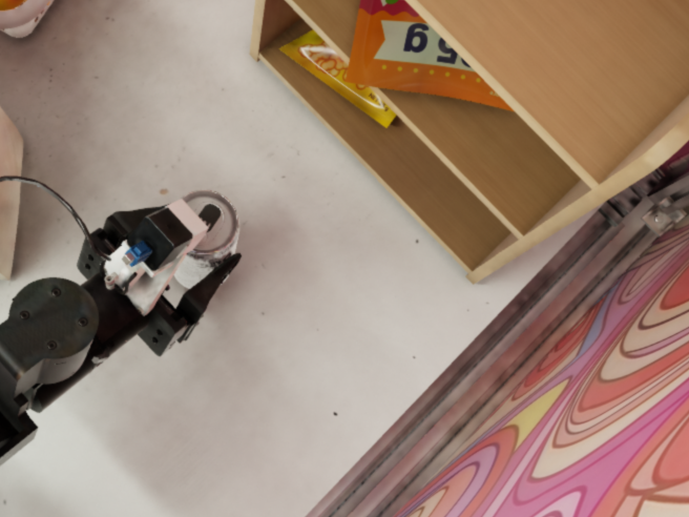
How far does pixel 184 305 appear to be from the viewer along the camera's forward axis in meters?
0.73

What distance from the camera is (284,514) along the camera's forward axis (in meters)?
0.84

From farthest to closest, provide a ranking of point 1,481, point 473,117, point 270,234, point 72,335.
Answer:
point 270,234
point 1,481
point 473,117
point 72,335

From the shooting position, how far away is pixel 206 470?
84.3cm

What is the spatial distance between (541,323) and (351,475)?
0.848 ft

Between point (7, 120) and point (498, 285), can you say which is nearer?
point (7, 120)

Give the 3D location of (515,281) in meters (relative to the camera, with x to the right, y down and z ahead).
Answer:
(0.169, 0.022, 0.922)

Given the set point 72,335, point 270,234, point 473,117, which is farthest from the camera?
point 270,234

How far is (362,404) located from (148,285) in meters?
0.27

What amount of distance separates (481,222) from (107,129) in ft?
1.22

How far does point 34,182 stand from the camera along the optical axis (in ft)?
2.07

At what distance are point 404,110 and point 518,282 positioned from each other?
0.25m

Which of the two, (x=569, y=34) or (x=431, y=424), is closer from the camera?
(x=569, y=34)

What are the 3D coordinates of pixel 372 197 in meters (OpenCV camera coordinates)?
(0.027, -0.061, 0.918)

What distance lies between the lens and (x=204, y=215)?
2.422 ft

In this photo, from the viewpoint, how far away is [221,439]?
2.790 ft

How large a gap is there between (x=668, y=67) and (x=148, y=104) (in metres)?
0.49

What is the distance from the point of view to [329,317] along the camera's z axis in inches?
34.94

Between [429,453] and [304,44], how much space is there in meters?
0.42

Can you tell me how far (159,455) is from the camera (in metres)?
0.84

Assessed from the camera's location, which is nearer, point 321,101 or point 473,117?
point 473,117

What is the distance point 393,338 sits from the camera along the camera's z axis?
892mm

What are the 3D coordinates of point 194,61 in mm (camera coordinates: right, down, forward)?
(-148, -195, 920)
